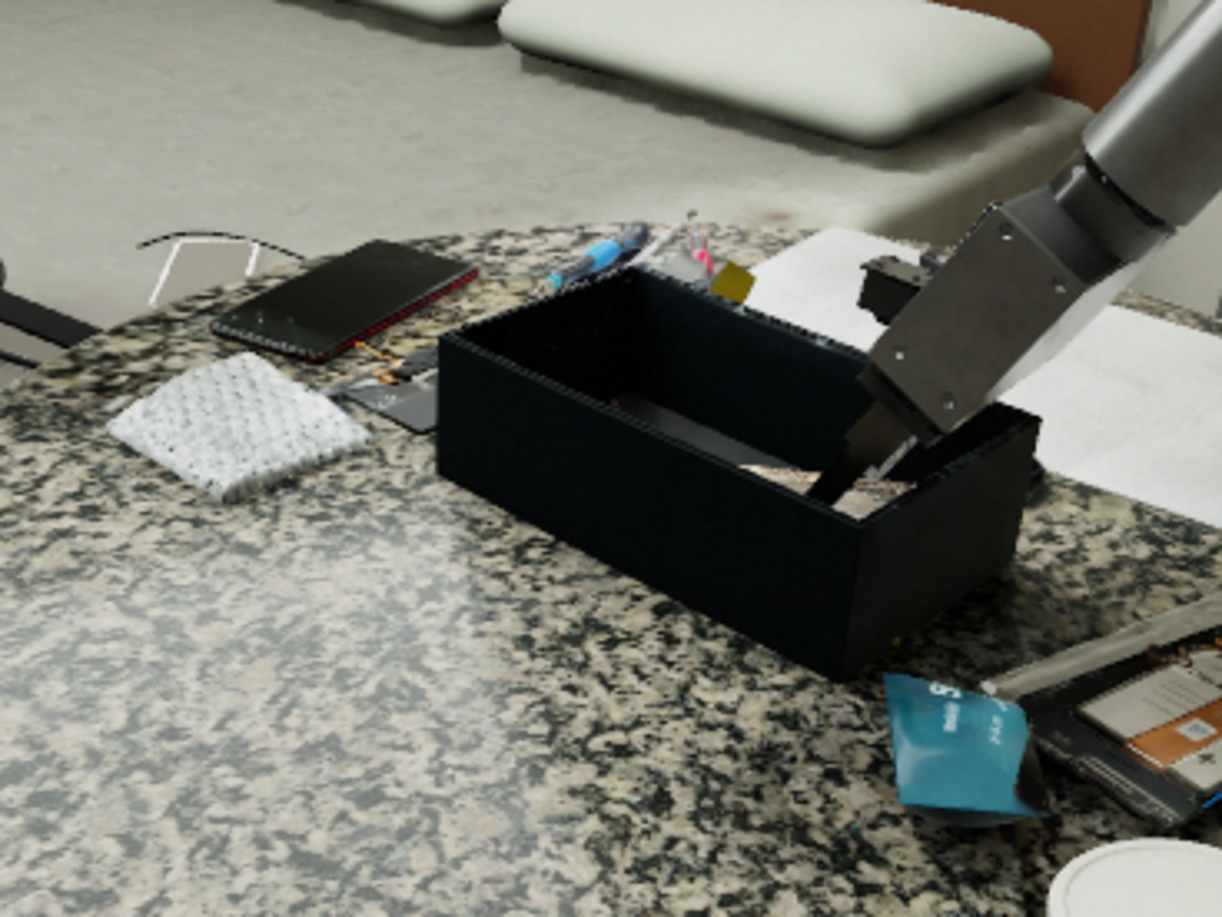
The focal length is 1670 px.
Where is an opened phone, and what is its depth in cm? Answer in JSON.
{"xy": [1190, 715], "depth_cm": 63.3}
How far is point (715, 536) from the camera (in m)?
0.68
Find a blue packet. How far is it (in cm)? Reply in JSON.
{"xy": [941, 742], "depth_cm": 58.4}
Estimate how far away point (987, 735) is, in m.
0.59
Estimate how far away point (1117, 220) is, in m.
0.61
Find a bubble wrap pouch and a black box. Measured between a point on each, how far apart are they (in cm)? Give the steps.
Bubble wrap pouch: at (244, 443), depth ≈ 78.9 cm
Black box: at (672, 506), depth ≈ 68.7 cm
Offset in the image plane ≈ 20.3 cm
Depth offset = 78.9 - 68.7 = 10.2 cm
Distance = √(offset in the image plane² + depth offset²) = √(20.3² + 10.2²) = 22.7 cm
